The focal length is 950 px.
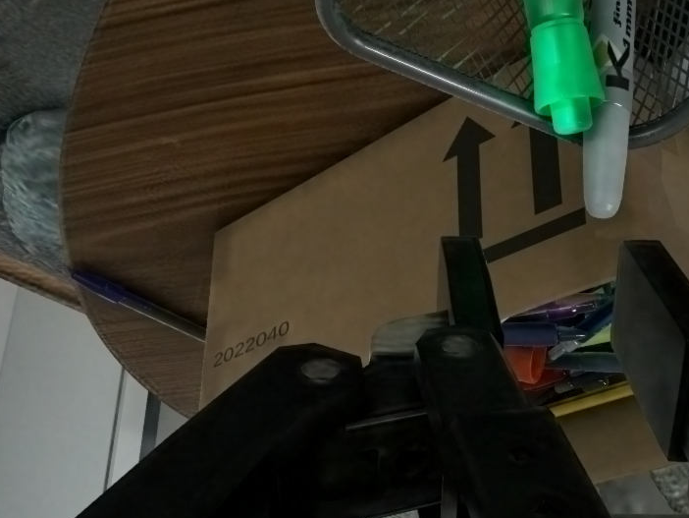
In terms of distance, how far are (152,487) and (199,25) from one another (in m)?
0.28

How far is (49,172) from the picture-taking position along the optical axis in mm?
1263

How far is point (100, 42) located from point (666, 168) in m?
0.22

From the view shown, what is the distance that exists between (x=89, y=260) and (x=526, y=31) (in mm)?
278

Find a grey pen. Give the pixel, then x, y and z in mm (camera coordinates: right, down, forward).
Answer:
[609, 146], at (62, -26, 220)

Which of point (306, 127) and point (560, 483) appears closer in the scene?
point (560, 483)

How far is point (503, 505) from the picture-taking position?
0.296 ft

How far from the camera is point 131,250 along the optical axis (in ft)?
1.68

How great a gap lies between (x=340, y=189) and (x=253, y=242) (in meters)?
0.06

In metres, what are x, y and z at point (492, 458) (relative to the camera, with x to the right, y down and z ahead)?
(0.015, 0.020, 0.097)

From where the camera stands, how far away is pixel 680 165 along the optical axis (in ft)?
1.14

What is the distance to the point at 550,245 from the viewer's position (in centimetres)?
32.2

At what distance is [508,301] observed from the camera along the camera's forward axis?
32.6cm

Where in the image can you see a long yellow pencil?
(590, 397)

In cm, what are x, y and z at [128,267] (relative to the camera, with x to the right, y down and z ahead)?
(-11.8, 0.5, 52.9)

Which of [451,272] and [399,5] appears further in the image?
[399,5]

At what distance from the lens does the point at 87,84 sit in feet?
1.28

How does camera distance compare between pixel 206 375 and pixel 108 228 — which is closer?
pixel 206 375

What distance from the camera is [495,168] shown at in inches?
14.02
